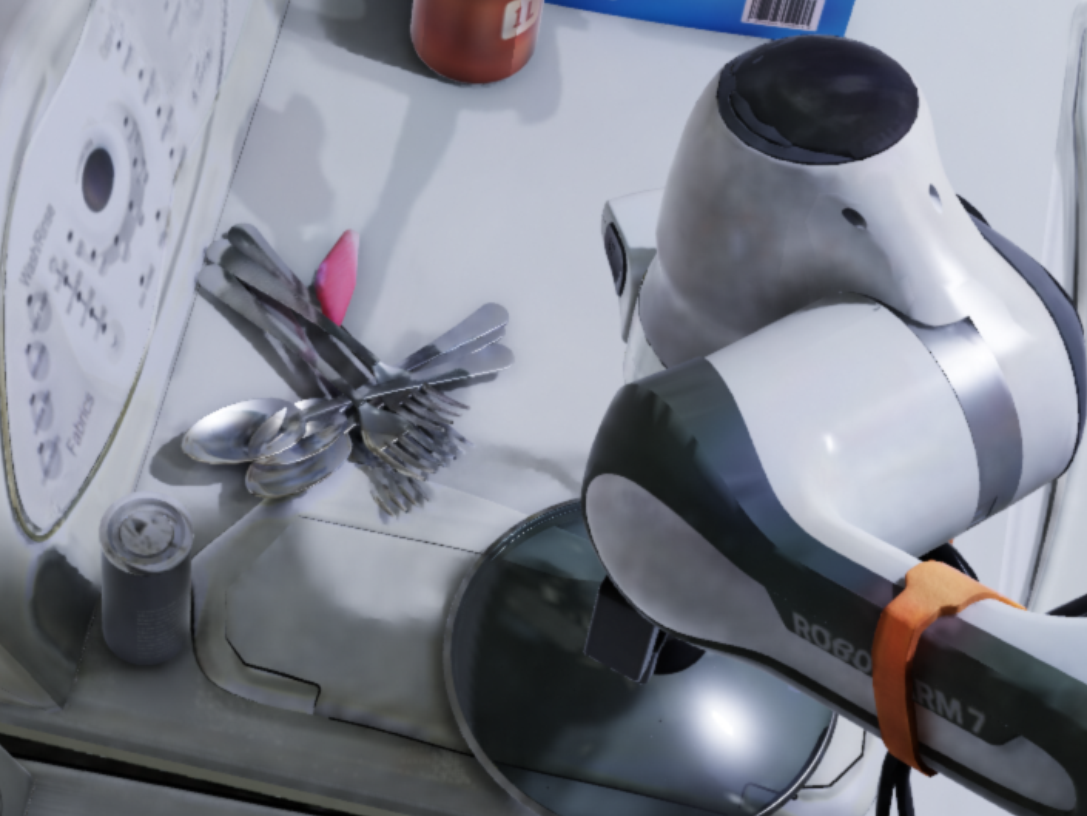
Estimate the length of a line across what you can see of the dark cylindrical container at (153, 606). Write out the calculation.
True size: about 4.1 cm
Edge pixels: (101, 606), (189, 606)
Size in the image = 189 - 101 = 88 px
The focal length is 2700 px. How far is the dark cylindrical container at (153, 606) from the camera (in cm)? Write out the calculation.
Distance = focal length * true size / size in the image = 2700 * 4.1 / 88 = 125.8 cm
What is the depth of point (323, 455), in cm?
133.0
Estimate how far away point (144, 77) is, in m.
1.349
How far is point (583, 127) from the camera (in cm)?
145.6
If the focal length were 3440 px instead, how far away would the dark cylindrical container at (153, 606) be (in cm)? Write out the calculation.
Distance = focal length * true size / size in the image = 3440 * 4.1 / 88 = 160.3 cm
